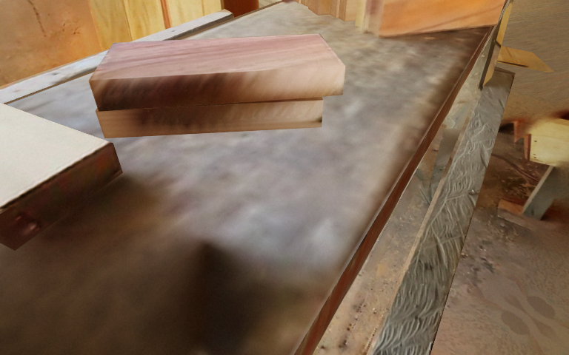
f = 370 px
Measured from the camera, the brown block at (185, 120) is 26cm away.
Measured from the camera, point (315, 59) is 27cm away.
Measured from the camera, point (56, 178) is 19cm away.
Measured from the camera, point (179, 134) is 27cm away.
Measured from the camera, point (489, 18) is 49cm away.
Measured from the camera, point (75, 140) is 22cm away.
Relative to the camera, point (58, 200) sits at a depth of 20cm.
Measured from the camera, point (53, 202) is 19cm away.
